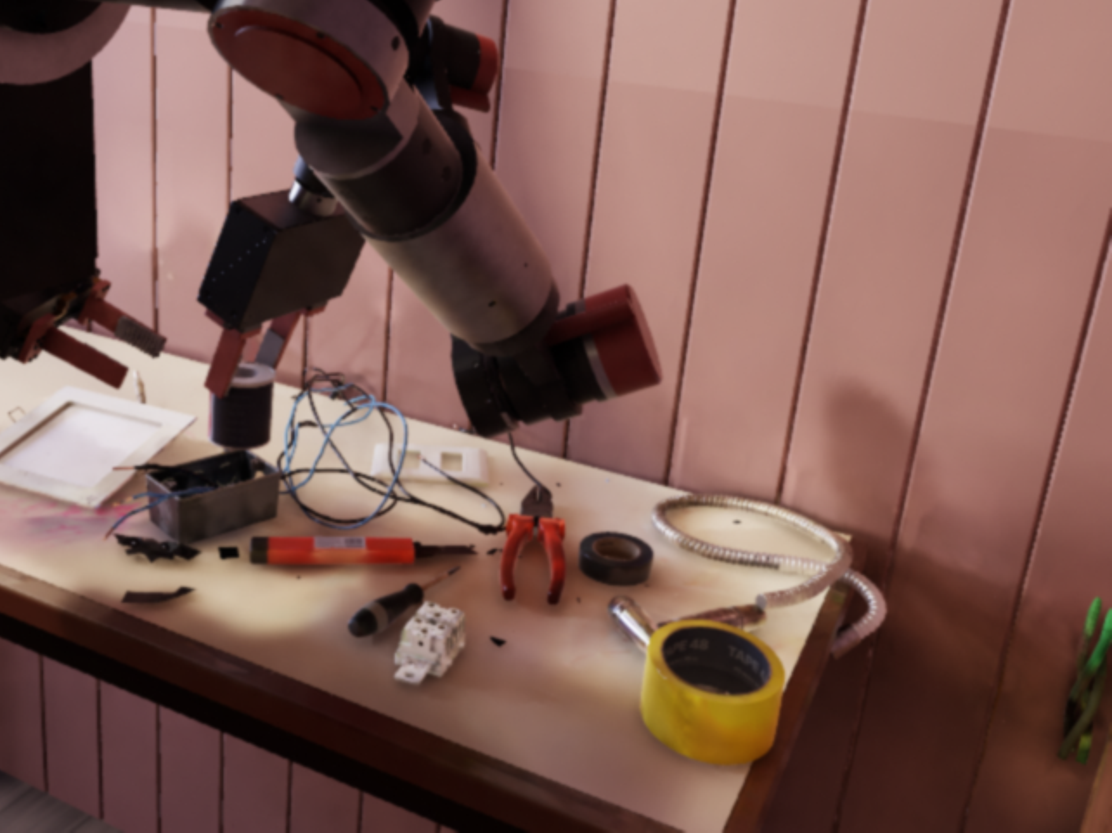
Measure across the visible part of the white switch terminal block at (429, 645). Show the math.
True size ≈ 4.6 cm
Edges: (400, 636), (456, 653)
Size in pixels = √((456 − 400)² + (653 − 636)²) = 59 px
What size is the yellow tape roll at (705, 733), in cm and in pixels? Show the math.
True size ≈ 9.5 cm
Edges: (642, 680), (780, 703)
Size in pixels = √((780 − 642)² + (703 − 680)²) = 140 px
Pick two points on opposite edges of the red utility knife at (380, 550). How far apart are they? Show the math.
True size ≈ 19.7 cm
Edges: (249, 550), (472, 550)
Size in pixels = 472 − 249 = 223 px
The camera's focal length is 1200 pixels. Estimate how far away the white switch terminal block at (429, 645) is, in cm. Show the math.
Depth = focal length × true size / size in pixels = 1200 × 4.6 / 59 = 93.6 cm
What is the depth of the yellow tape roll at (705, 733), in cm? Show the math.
Depth = focal length × true size / size in pixels = 1200 × 9.5 / 140 = 81.4 cm
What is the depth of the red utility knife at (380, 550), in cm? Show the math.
Depth = focal length × true size / size in pixels = 1200 × 19.7 / 223 = 106.0 cm
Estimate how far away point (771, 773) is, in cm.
81.5
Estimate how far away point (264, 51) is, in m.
0.44
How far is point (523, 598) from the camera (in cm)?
100.7
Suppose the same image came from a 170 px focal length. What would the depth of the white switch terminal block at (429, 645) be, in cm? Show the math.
Depth = focal length × true size / size in pixels = 170 × 4.6 / 59 = 13.3 cm
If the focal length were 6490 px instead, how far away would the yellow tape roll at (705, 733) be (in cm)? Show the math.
Depth = focal length × true size / size in pixels = 6490 × 9.5 / 140 = 440.4 cm
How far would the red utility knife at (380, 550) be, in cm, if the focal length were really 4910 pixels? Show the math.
Depth = focal length × true size / size in pixels = 4910 × 19.7 / 223 = 433.8 cm
